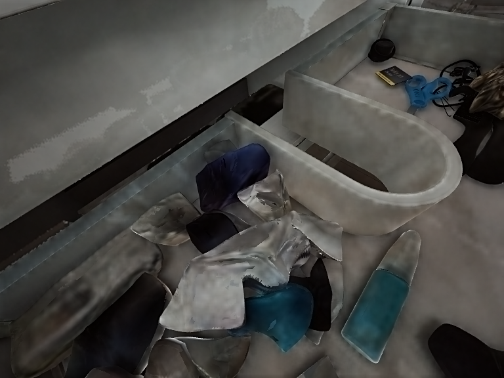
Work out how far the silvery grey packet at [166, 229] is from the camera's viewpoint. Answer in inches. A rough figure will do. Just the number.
7
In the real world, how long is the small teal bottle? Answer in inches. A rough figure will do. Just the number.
5
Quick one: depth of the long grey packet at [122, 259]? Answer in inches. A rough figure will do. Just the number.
7
